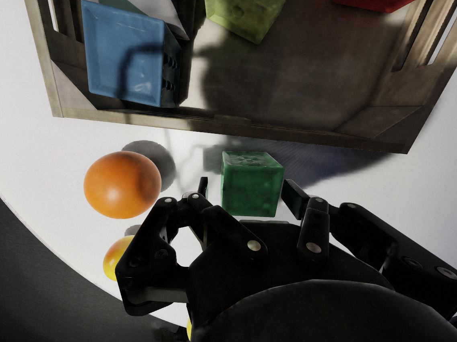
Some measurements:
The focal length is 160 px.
Is pixel (365,90) sitting left or right of the fingertips?
That's right.
How far is it, along the gripper's heading, from the fingertips to pixel (365,90)?
Around 2.8 centimetres to go.
Up-down offset from the TCP line to pixel (365,90), per the wrist camera?
9.2 centimetres up in the tool frame.
From fingertips to pixel (236,34), what's the distance?
I'd put it at 14.3 centimetres.
distance from fingertips to pixel (441,213)?
Around 28.3 centimetres, I'd say.
